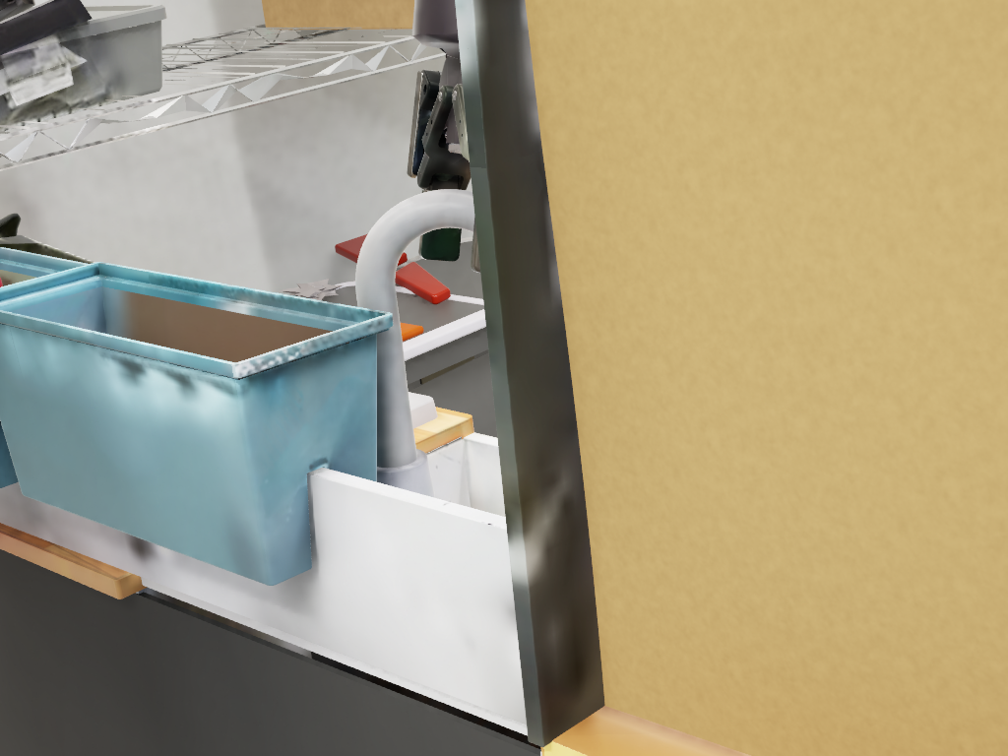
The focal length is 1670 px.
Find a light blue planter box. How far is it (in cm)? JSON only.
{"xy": [140, 356], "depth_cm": 82.3}
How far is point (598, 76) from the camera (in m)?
0.656
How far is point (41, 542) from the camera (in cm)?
103.9
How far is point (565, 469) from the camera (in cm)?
73.0
